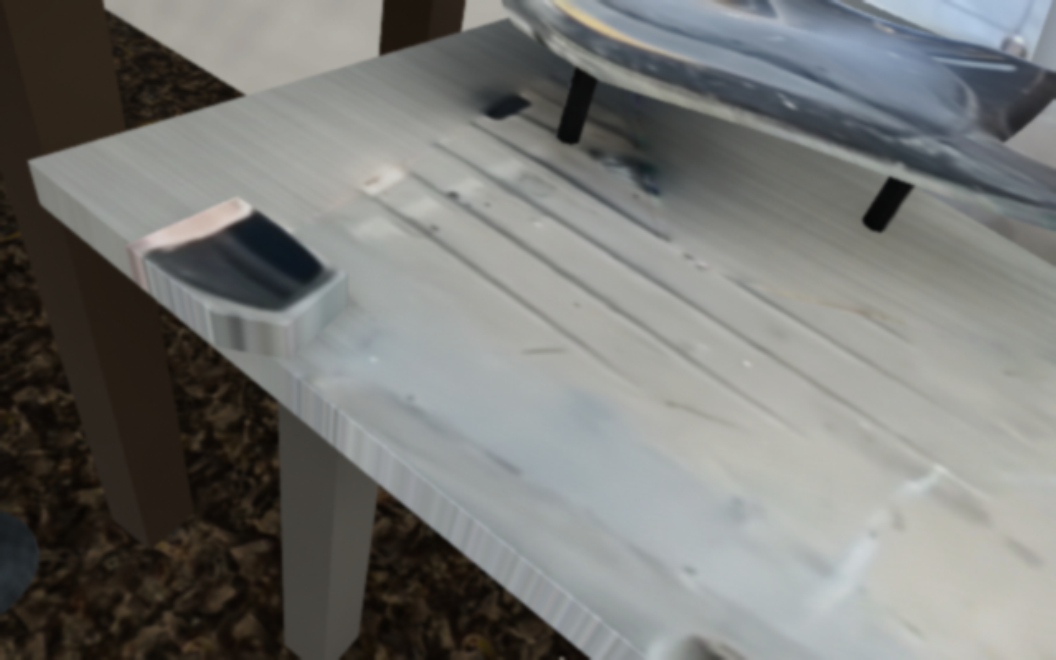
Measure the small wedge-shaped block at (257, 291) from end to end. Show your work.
Physical size ≈ 7.4 cm
Endpoints: (166, 227), (318, 334)
Apparent size = √((318 - 166)² + (334 - 227)²) = 186 px
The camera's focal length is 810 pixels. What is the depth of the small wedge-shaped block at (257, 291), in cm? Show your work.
Depth = focal length × physical size / apparent size = 810 × 7.4 / 186 = 32.2 cm
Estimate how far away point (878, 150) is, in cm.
35.9
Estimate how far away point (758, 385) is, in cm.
35.8
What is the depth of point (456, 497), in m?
0.294
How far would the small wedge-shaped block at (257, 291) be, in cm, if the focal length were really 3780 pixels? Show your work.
Depth = focal length × physical size / apparent size = 3780 × 7.4 / 186 = 150.4 cm
